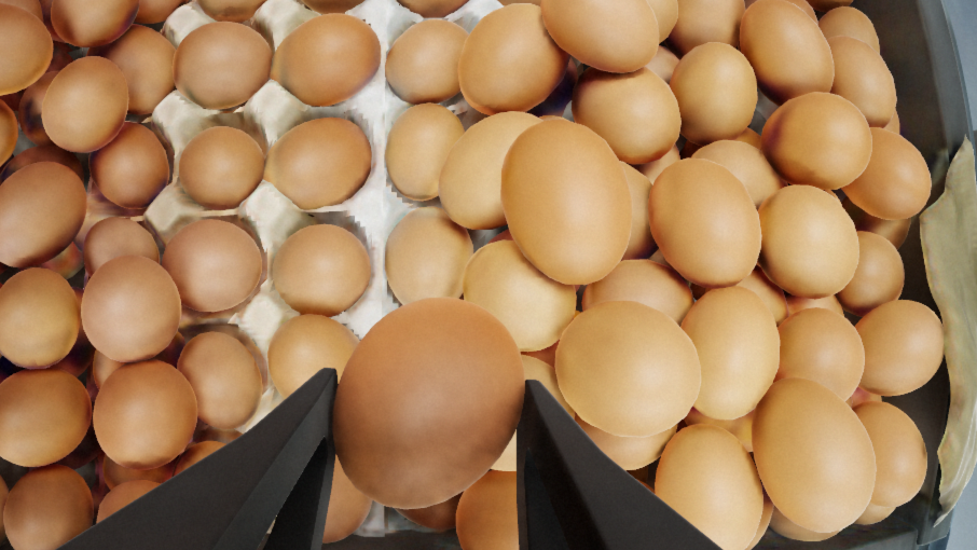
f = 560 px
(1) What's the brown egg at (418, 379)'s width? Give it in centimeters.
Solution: Around 3.5 centimetres across.
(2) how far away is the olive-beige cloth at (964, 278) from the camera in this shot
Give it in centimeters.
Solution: 17.4 centimetres from the camera.
